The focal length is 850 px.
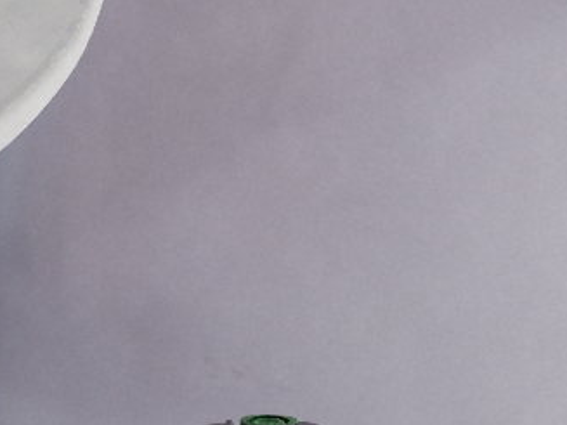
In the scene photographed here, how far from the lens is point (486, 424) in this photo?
0.804 metres

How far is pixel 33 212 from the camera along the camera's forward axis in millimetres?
781

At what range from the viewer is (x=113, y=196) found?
781 mm

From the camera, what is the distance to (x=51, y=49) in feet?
0.911

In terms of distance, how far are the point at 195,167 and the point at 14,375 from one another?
0.258 meters

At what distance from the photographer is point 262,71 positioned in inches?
30.50

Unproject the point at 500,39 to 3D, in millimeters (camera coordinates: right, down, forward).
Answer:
(197, -157, 777)

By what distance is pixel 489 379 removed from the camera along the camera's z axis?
31.52 inches

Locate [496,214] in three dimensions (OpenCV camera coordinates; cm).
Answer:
(19.8, 0.2, 78.9)

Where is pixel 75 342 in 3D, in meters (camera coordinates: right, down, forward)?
(-0.194, 0.122, 0.793)

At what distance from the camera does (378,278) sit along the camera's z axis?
0.792 m

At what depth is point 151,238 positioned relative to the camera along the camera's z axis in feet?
2.576

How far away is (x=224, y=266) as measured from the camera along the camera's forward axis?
0.789m
